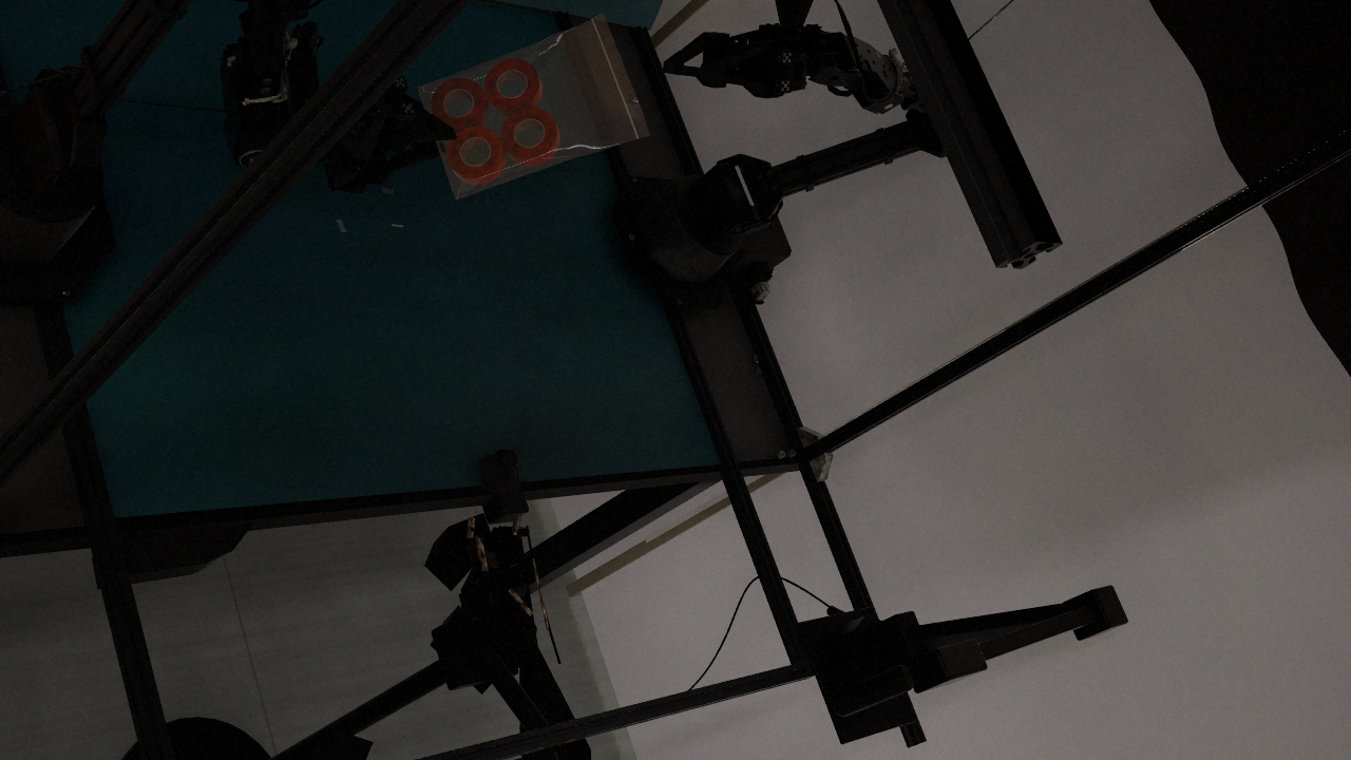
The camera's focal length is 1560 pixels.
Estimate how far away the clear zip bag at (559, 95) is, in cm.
164.6
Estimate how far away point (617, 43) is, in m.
2.344
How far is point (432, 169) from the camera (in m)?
1.939
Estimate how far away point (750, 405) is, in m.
2.164
